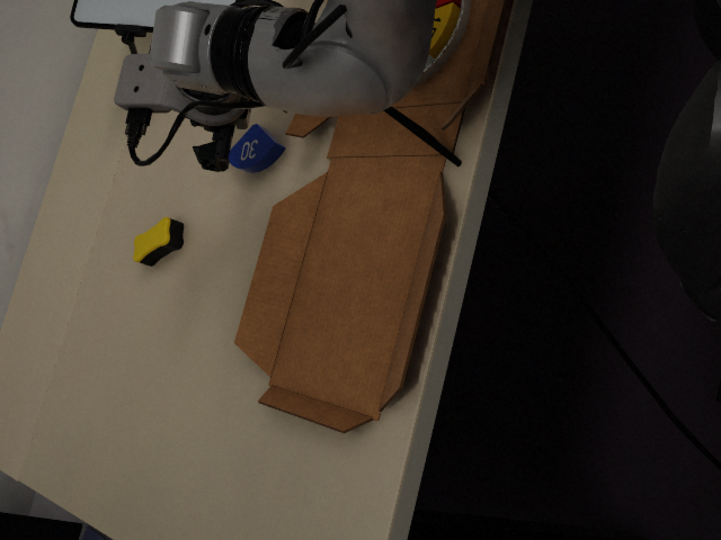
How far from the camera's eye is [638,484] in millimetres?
1241

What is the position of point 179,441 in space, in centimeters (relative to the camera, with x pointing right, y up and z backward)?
(-18.5, -17.6, -80.7)

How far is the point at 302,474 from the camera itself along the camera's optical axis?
67.1cm

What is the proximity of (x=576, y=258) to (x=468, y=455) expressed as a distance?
416 millimetres

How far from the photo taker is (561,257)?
145.2 cm

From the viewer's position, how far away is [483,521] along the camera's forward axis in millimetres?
930

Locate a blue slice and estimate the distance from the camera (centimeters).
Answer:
(255, 158), 82.4 centimeters

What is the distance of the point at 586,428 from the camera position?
4.352 feet

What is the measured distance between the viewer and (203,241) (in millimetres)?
881

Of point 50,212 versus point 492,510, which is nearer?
point 50,212

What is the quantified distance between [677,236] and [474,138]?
23.3 cm

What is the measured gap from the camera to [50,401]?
3.383 feet

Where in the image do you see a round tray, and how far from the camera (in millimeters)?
(430, 71), 686 millimeters

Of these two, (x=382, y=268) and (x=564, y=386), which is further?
(x=564, y=386)

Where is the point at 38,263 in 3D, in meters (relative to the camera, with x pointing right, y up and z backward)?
(-0.480, 0.009, -1.179)

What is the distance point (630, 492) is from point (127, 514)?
0.792m

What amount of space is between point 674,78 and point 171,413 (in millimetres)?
1059

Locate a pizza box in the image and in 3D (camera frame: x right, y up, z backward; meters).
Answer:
(348, 336), at (-0.010, -0.057, -0.674)

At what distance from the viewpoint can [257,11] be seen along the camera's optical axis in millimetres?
530

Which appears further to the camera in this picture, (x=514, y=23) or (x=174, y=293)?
(x=174, y=293)
